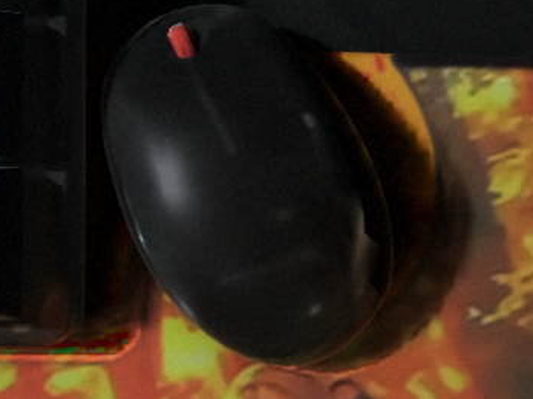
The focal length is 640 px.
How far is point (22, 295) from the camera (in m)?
0.159
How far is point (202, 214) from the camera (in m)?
0.147
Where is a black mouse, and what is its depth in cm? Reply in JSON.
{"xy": [277, 266], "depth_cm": 14.6}
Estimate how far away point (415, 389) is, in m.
0.164
